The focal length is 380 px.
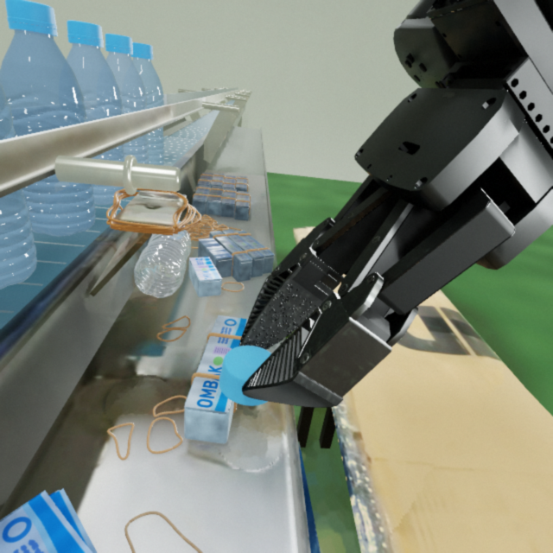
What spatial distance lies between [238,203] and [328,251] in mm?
516

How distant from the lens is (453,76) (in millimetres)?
176

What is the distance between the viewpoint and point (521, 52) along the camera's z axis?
13.7cm

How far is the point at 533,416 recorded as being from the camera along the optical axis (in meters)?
0.501

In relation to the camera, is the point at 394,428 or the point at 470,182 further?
the point at 394,428

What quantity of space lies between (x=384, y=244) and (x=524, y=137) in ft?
0.206

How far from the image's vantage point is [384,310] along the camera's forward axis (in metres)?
0.171

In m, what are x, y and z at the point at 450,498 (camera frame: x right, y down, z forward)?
(0.176, 0.225, 0.379)

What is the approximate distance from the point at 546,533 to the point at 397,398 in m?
0.190

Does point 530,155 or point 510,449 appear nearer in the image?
point 530,155

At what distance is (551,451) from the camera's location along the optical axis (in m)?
0.450

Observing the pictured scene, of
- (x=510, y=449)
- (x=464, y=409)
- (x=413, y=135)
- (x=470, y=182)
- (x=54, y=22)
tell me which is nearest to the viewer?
(x=470, y=182)

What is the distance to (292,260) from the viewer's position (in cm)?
22.4

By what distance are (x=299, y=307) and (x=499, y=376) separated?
1.617 feet

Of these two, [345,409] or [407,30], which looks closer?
[407,30]

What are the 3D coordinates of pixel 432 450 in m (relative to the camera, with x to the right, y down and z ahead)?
(0.179, 0.200, 0.431)

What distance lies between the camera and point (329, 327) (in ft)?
0.518

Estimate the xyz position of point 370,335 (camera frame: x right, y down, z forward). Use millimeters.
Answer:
(39, 24, 155)

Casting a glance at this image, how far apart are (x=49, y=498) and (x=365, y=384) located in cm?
40.0

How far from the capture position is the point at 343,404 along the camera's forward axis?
47.8 centimetres

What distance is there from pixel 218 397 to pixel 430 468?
11.23 inches

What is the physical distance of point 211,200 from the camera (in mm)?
699

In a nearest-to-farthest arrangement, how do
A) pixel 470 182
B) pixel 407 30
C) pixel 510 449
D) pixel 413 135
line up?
pixel 470 182
pixel 413 135
pixel 407 30
pixel 510 449
